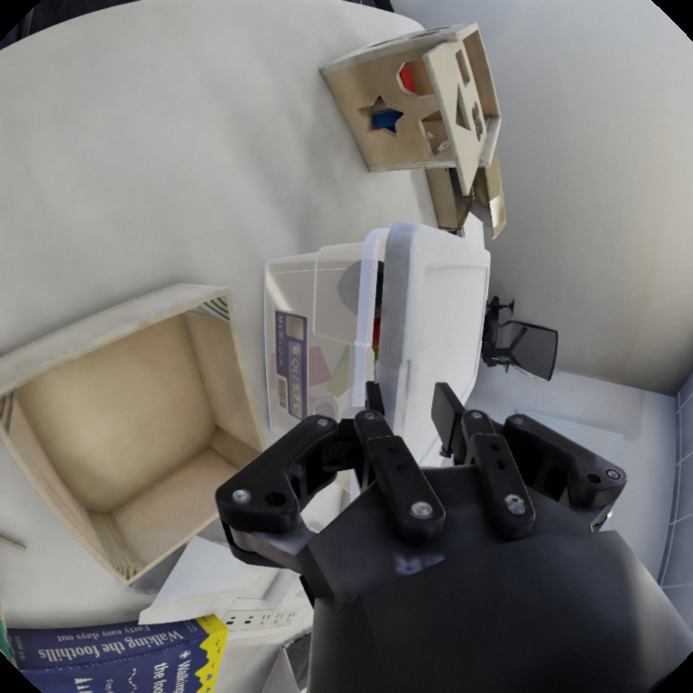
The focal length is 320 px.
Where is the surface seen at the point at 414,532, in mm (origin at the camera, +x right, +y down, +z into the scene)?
(16, 43, 64)

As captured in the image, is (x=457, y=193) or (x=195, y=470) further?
(x=457, y=193)

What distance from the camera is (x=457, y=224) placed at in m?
0.51

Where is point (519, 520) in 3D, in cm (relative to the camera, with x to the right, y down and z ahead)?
(4.2, 4.2, 6.2)

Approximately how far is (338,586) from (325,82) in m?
0.37

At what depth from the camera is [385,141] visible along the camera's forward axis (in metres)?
0.28

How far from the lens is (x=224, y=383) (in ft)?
0.62

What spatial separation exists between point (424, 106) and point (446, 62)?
6.5 cm

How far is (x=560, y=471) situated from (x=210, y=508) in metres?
0.19

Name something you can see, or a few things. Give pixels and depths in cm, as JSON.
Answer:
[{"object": "wooden shape sorter box", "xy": [441, 55], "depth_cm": 15.7}, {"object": "wooden tray", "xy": [171, 387], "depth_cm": 19.3}]

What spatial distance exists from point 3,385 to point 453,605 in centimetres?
14.8

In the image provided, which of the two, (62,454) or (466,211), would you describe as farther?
(466,211)

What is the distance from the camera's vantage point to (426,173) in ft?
1.50

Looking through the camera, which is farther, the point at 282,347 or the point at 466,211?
the point at 466,211

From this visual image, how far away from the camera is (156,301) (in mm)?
144

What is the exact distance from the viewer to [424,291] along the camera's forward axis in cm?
17.7

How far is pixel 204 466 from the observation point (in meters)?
0.21

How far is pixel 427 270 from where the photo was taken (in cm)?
17.5
